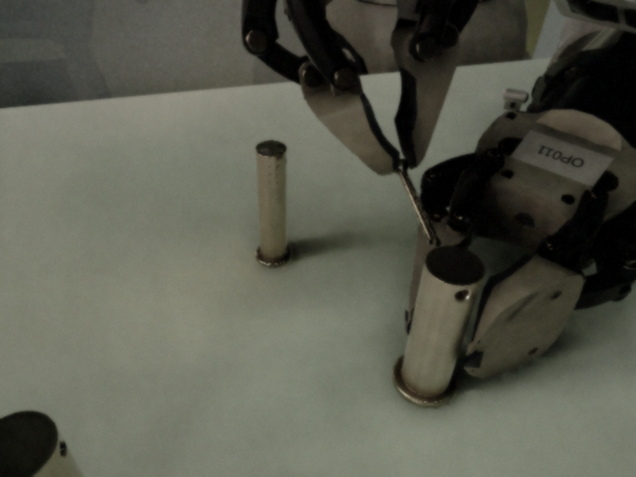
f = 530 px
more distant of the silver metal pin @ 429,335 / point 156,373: Point 156,373
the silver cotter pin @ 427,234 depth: 0.19 m
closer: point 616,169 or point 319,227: Point 616,169
